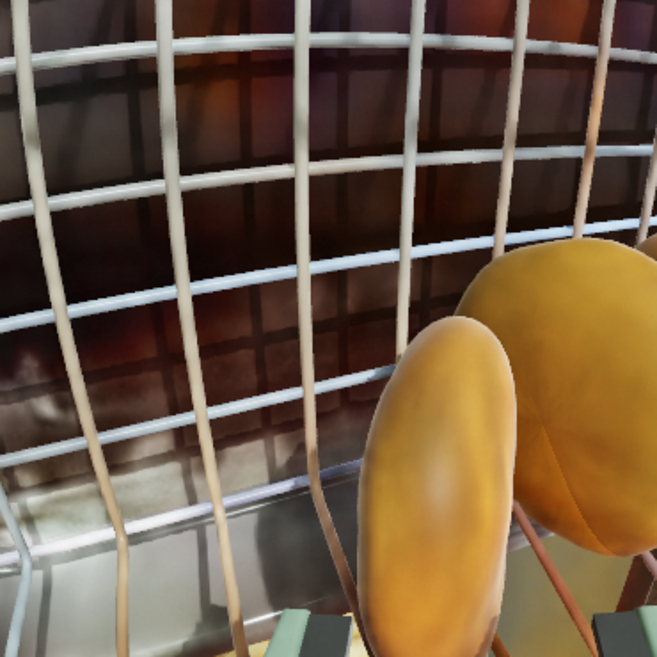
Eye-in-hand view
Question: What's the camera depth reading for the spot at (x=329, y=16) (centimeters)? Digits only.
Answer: 17.3

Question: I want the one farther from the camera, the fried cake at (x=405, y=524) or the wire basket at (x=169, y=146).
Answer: wire basket

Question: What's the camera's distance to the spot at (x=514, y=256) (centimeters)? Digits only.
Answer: 17.2

